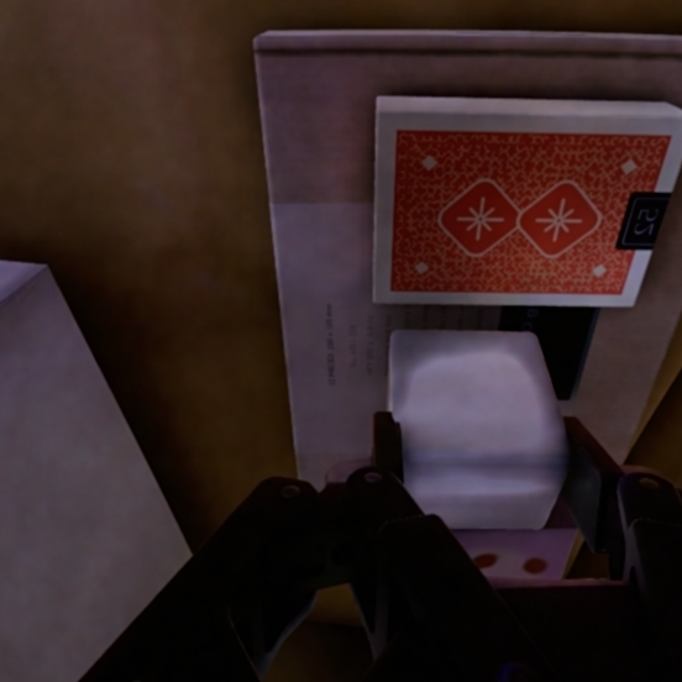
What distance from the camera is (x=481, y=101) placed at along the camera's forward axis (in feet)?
0.49

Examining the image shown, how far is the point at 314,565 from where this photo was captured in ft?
0.38

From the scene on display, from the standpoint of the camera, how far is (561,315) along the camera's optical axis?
20.4cm

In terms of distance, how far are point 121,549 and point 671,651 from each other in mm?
203

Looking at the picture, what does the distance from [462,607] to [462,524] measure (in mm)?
96

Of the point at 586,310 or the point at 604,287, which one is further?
the point at 586,310

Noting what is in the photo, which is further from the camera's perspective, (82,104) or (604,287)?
(82,104)

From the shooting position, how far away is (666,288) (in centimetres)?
19.2

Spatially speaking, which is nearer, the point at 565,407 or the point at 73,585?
the point at 73,585

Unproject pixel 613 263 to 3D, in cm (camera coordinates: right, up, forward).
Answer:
(9.1, 2.6, 16.6)

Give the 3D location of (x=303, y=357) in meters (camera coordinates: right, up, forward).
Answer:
(-0.015, -0.006, 0.221)

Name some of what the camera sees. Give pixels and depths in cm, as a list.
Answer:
- white rounded block (513,465): 14.6 cm

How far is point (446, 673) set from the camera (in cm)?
7.3

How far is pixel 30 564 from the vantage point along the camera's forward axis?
0.18 metres

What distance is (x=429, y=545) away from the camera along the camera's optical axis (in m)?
0.09

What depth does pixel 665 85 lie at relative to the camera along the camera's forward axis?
0.490 ft

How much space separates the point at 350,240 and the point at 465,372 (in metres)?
0.06

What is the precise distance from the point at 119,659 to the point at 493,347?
0.426 feet
